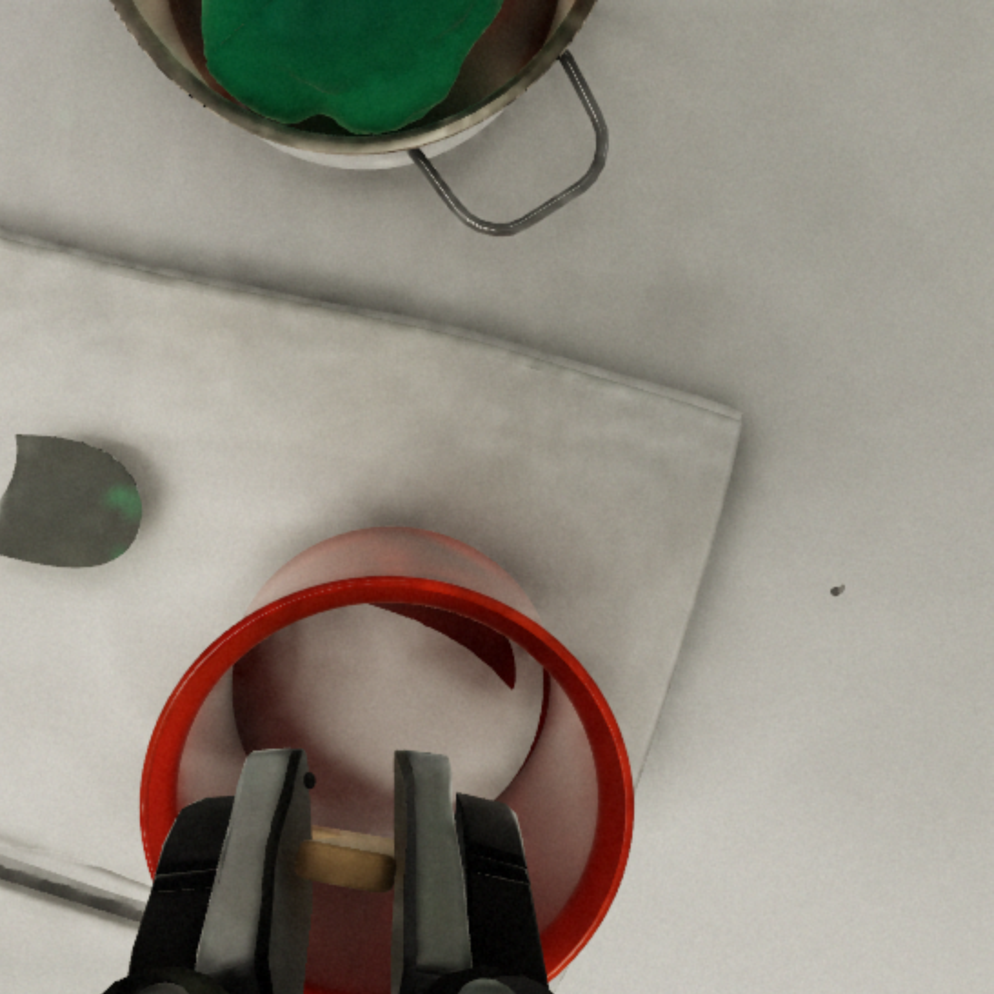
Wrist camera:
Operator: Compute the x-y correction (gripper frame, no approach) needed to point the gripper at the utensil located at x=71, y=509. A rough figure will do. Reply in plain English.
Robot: You'd move 7cm to the left and 2cm down.
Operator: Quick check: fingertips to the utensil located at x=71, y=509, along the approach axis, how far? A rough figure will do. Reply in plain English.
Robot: Roughly 15cm ahead of the tips.
